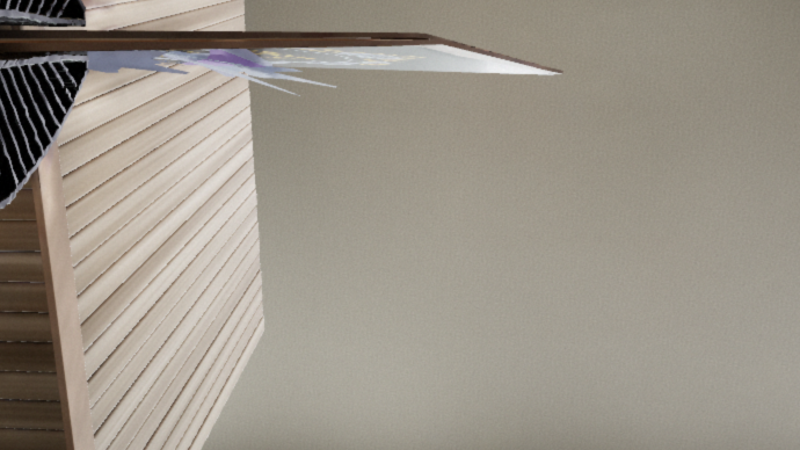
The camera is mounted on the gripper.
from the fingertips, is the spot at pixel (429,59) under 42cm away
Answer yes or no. Yes.
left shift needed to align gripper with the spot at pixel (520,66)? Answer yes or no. No.
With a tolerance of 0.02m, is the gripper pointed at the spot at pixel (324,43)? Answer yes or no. No.
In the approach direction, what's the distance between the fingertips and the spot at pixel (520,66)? Roughly 21.3cm.
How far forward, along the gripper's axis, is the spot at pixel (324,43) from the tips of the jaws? Roughly 6.1cm.
